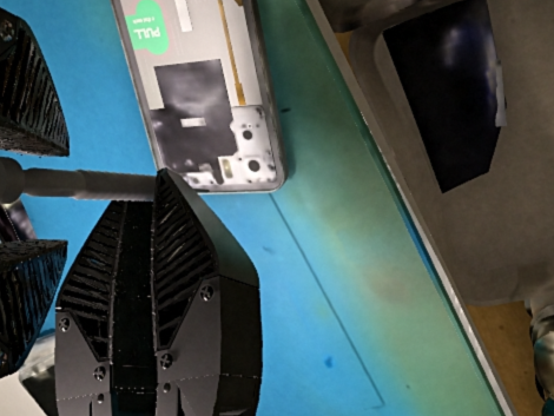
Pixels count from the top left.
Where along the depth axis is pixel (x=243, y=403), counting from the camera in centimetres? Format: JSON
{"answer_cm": 20.4}
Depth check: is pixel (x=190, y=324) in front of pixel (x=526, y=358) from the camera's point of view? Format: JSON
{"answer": true}
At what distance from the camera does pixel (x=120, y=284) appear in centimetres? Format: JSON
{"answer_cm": 22.2}
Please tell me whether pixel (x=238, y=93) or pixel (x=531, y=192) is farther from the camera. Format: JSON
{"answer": "pixel (x=531, y=192)"}
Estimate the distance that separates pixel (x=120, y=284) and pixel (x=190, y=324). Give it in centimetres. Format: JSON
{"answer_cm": 3.6}
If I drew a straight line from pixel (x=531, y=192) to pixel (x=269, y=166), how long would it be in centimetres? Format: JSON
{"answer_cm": 16.2}
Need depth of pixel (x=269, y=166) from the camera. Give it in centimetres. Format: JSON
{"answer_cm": 30.4}
